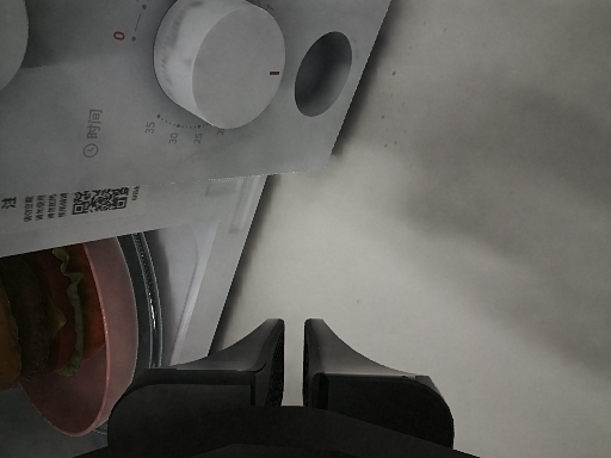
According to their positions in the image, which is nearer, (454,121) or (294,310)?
(454,121)

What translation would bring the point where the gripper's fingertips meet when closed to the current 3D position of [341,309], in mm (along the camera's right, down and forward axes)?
(26, 8, 114)

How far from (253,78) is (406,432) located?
106 mm

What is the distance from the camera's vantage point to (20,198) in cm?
15.4

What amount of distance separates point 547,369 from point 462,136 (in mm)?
111

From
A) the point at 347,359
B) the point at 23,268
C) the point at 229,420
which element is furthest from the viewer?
the point at 23,268

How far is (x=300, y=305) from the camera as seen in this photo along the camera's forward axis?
0.915ft

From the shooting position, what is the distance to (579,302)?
182mm

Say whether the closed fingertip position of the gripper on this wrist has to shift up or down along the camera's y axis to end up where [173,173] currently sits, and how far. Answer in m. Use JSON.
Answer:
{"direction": "up", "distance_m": 0.060}

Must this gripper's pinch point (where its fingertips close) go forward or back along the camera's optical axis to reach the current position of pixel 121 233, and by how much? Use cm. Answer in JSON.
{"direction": "forward", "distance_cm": 5.1}

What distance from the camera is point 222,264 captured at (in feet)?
0.88

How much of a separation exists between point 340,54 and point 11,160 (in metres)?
0.14

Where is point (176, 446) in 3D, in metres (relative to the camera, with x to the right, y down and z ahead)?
(-0.015, 0.026, 0.051)

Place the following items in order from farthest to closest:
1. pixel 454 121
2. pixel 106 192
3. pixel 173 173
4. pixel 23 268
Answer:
1. pixel 23 268
2. pixel 454 121
3. pixel 106 192
4. pixel 173 173

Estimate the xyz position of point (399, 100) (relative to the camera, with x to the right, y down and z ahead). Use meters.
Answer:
(0.047, -0.064, 0.217)

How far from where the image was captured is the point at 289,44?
162 mm

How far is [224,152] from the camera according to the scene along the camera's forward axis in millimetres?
168

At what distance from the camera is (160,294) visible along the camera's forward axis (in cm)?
29.4

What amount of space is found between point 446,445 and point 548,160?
0.484 feet

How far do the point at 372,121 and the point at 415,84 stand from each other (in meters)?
0.03

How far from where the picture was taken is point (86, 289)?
294 millimetres

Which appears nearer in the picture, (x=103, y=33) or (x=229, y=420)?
(x=229, y=420)

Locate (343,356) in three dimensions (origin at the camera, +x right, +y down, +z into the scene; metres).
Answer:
(0.009, 0.029, 0.100)

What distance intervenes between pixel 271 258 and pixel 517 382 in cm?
15.7

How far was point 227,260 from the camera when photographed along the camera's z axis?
0.889 feet

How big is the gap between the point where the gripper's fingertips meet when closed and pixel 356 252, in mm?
110

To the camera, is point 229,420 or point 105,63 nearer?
point 229,420
